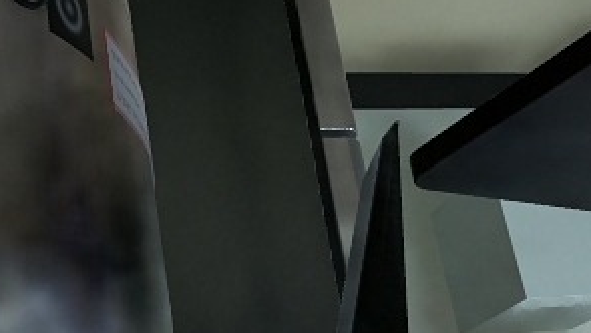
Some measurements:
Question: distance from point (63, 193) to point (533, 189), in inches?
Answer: ~21.5 in

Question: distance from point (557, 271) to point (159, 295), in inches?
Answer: ~63.1 in

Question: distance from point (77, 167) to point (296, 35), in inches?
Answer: ~35.9 in

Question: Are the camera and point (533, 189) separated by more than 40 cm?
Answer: yes

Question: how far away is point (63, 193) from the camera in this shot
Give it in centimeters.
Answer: Somewhere near 12.2 cm.

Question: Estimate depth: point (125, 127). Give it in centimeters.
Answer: I'd say 15.0 cm.

